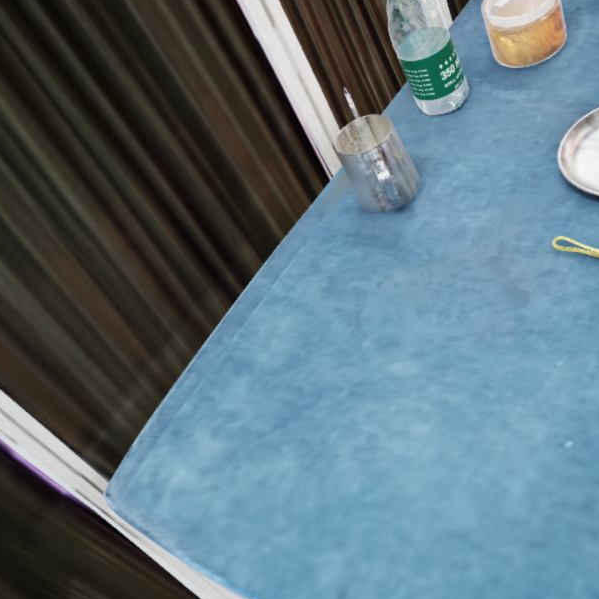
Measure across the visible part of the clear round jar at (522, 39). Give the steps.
Physical size: about 8.4 cm
Edges: (492, 50), (565, 26)
Apparent size = sqrt((565 - 492)^2 + (50 - 26)^2) = 77 px
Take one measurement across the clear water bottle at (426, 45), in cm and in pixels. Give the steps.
Physical size: about 6.0 cm
Edges: (398, 58), (450, 36)
Apparent size = sqrt((450 - 398)^2 + (58 - 36)^2) = 56 px
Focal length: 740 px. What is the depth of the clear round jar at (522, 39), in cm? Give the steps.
Distance = focal length * physical size / apparent size = 740 * 8.4 / 77 = 80.7 cm
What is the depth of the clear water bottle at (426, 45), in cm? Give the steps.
Distance = focal length * physical size / apparent size = 740 * 6.0 / 56 = 79.3 cm
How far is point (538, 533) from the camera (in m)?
0.491
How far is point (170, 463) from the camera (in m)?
0.647
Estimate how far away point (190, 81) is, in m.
0.746
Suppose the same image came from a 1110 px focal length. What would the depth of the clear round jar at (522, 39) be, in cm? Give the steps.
Distance = focal length * physical size / apparent size = 1110 * 8.4 / 77 = 121.1 cm
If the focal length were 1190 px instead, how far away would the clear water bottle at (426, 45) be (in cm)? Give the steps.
Distance = focal length * physical size / apparent size = 1190 * 6.0 / 56 = 127.5 cm
